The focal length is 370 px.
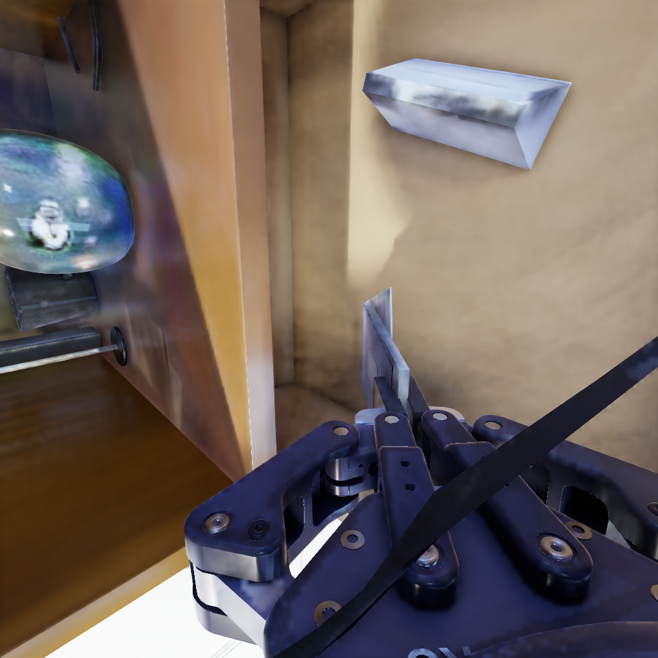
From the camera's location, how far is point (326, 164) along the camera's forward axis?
288mm

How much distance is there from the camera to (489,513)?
0.269 ft

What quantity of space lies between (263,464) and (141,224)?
249 millimetres

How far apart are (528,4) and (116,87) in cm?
26.3

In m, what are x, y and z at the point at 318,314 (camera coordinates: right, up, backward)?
(-0.009, 0.013, -0.330)

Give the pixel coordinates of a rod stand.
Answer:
[119, 344]

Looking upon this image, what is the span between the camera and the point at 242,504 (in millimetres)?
87

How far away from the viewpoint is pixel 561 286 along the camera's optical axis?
18.7 centimetres

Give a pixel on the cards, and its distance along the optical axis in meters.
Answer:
(380, 319), 0.199 meters

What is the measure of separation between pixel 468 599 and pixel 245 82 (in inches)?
8.10

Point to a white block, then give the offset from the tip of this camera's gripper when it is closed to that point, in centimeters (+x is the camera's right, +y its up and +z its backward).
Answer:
(512, 137), offset (5.5, 11.8, 0.3)

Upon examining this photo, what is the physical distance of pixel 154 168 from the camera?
0.244m

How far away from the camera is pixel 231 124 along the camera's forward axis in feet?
0.566

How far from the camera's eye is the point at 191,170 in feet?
0.683

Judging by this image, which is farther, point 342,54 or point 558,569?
point 342,54

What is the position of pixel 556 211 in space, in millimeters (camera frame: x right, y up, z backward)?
(113, 58, -183)

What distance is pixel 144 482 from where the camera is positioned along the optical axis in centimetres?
25.2

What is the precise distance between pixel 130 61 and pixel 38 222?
0.391 feet

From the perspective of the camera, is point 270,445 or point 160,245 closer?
point 270,445

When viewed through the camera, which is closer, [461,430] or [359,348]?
[461,430]
